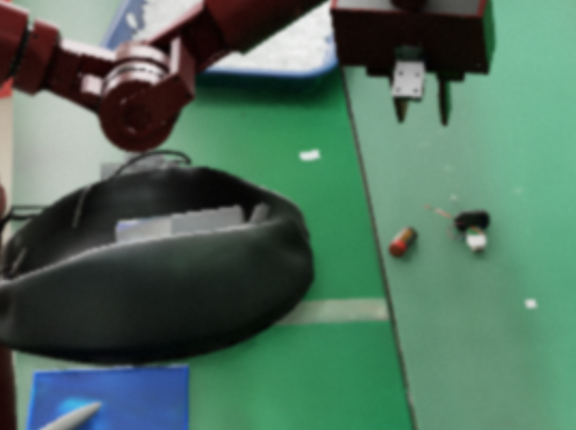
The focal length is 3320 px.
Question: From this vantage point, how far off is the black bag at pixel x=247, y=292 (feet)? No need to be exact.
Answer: 10 ft, roughly.

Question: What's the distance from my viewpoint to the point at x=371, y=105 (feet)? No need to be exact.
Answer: That's 11 ft.

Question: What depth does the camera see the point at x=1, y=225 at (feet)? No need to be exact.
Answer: The depth is 11 ft.

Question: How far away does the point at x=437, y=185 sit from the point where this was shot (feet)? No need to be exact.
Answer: 11 ft.

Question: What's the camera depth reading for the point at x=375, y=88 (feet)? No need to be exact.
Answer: 11 ft from the camera.

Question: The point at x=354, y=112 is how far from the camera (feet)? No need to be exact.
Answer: I'd say 11 ft.

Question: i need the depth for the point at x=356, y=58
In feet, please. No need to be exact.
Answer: The camera is 10 ft from the point at x=356, y=58.

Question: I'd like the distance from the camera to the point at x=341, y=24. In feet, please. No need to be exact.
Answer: Its depth is about 10 ft.

